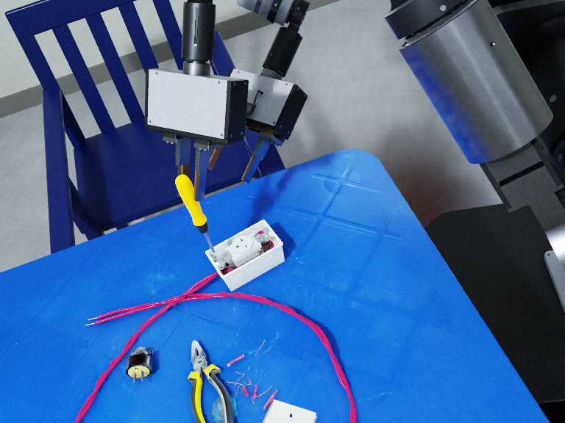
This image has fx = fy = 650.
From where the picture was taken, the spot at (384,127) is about 2.38 m away.
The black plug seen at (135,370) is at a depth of 0.95 m.
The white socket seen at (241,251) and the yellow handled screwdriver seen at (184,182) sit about 0.18 m from each other.
